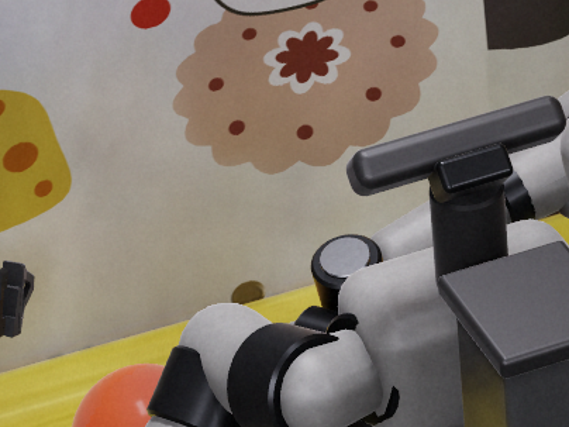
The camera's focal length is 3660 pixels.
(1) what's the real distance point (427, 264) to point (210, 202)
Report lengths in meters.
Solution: 0.63
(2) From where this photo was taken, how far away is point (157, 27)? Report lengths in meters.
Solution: 3.44
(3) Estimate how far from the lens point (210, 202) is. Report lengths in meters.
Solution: 3.58
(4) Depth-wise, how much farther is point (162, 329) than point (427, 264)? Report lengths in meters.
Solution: 0.67
